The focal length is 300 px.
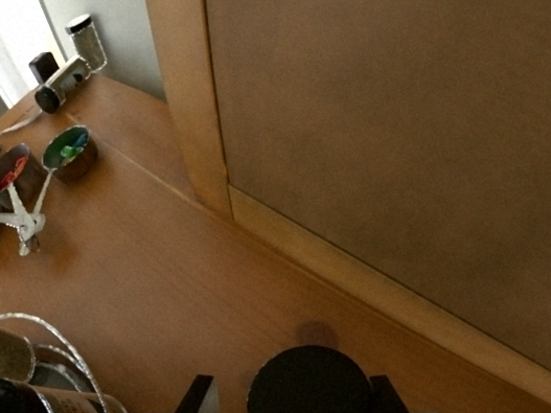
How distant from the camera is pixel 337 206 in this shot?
148 millimetres

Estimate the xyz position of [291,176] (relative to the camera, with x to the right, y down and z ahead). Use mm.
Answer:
(8, -16, 154)

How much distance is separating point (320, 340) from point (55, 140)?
331mm

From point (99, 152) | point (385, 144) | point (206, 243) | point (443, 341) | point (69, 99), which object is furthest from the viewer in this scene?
point (69, 99)

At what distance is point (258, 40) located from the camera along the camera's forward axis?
0.346 ft

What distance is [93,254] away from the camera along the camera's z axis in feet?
0.725

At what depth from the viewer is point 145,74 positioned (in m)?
0.380

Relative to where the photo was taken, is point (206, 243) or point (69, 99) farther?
point (69, 99)

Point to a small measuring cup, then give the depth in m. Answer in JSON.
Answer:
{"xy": [62, 173], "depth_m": 0.247}

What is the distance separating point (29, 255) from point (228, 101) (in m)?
0.248

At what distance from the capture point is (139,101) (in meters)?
0.331

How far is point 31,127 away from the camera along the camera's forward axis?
0.331 m

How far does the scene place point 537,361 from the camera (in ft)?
0.389

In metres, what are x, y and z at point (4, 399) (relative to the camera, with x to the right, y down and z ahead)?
(-0.114, 0.079, 0.069)

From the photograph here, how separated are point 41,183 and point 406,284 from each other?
366 mm

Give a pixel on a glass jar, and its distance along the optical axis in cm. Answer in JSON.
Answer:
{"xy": [86, 44], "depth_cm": 34.9}

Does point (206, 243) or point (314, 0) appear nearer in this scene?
point (314, 0)

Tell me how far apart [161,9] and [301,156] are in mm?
101

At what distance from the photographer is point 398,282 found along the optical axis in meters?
0.158
